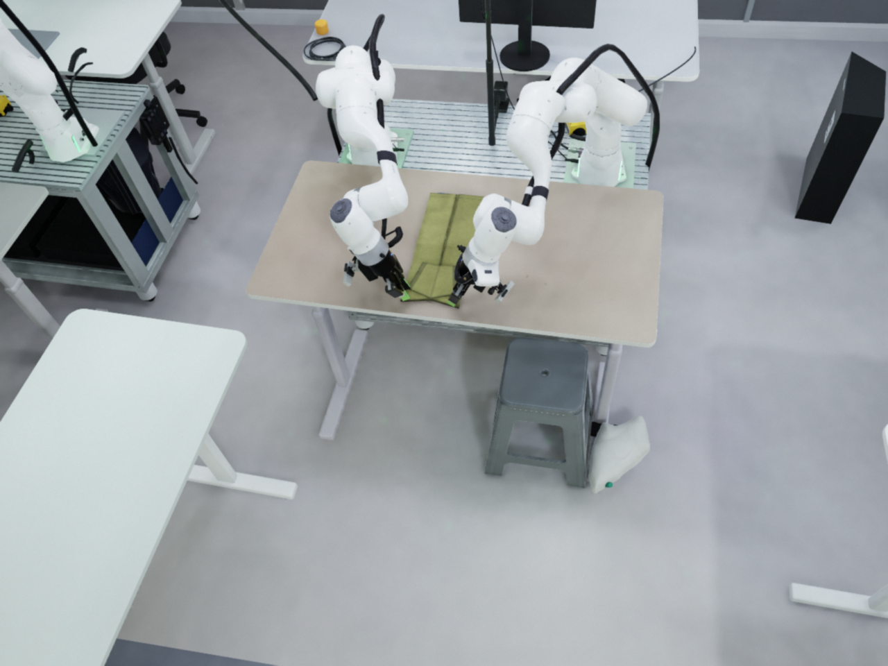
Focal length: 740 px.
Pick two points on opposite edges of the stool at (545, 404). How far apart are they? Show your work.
Actual span ~ 46.5 cm
Edge pixels: (536, 466), (555, 340)
Span in pixels = sqrt((555 - 536)**2 + (466 - 340)**2) = 127 px
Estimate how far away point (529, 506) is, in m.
2.678
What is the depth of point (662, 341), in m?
3.052
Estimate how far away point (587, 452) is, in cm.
278.6
